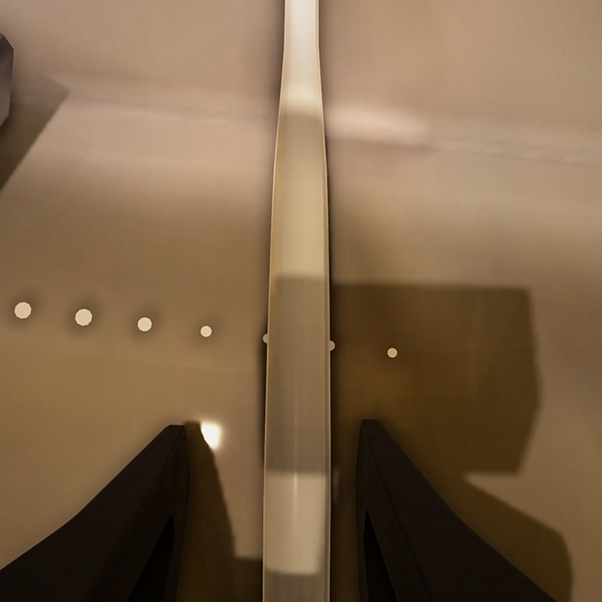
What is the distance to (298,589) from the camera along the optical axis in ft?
0.35

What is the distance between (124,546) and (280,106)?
0.264 ft

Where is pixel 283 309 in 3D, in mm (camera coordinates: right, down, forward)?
(-3, 2, 113)

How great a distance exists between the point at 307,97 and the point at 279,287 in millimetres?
35

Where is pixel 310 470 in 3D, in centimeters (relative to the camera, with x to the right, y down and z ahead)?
(0.2, 2.8, 10.9)

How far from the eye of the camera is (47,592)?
63 millimetres

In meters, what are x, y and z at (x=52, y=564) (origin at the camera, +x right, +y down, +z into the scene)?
(-0.026, 0.027, 0.068)

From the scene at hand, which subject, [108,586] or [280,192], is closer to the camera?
[108,586]

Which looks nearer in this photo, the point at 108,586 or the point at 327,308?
the point at 108,586

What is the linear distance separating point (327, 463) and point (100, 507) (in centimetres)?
4.2

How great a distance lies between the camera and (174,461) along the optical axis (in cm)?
10.0

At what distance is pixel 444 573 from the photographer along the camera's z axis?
6.4cm

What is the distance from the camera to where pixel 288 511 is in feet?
0.35

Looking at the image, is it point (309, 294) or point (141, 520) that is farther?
point (309, 294)

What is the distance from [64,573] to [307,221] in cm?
6.9

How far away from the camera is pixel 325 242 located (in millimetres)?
116

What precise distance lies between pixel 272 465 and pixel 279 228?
41mm

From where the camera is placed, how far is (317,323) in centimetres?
11.3

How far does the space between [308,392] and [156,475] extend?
0.03 meters

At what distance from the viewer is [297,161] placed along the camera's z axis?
11.7cm

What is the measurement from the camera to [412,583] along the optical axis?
67 millimetres
